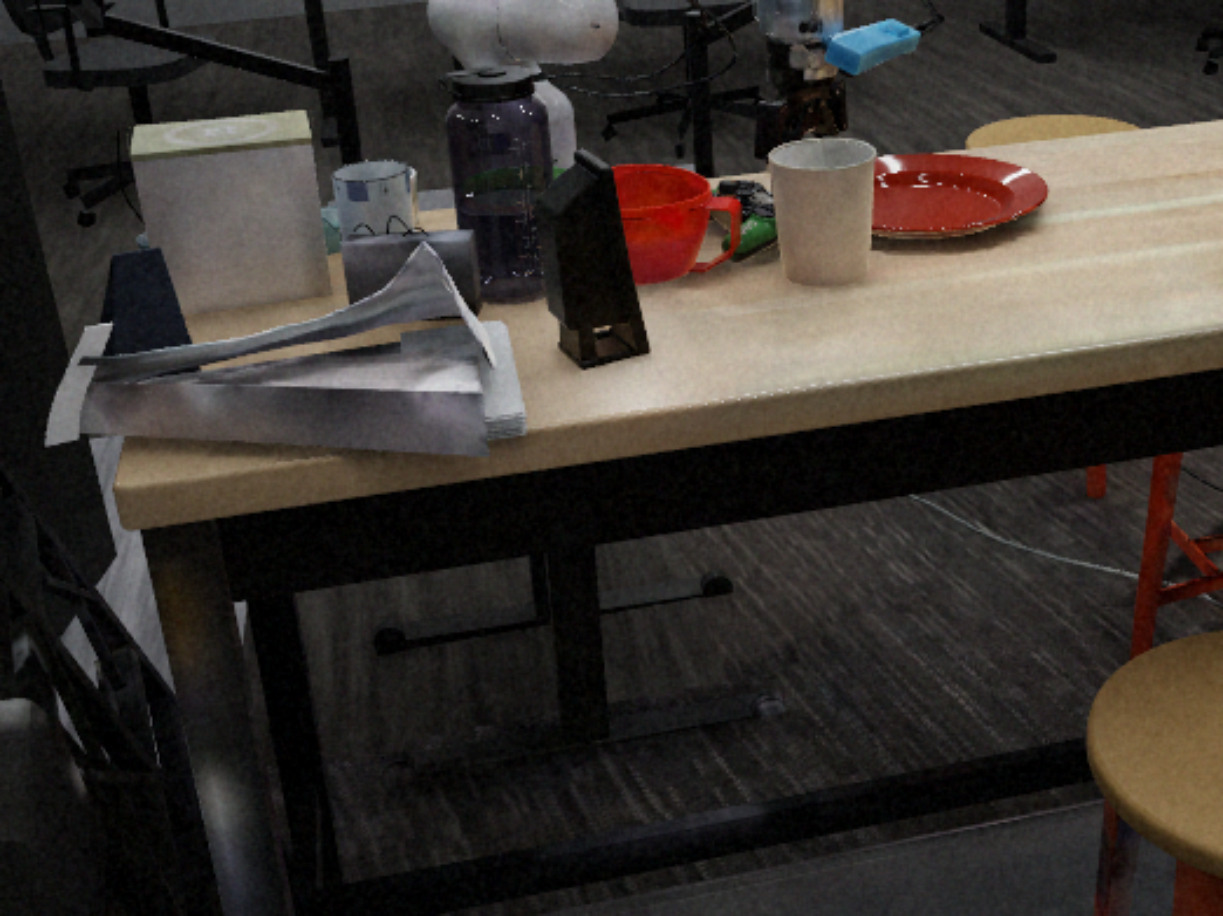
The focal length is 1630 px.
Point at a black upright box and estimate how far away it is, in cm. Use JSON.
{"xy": [582, 230], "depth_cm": 130.2}
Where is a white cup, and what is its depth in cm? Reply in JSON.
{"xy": [821, 197], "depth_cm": 144.9}
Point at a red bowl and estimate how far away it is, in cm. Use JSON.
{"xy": [652, 228], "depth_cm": 147.8}
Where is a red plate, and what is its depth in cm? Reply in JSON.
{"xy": [938, 214], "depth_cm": 166.0}
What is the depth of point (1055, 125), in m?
3.109
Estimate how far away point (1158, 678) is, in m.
1.461
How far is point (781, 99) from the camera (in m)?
1.686
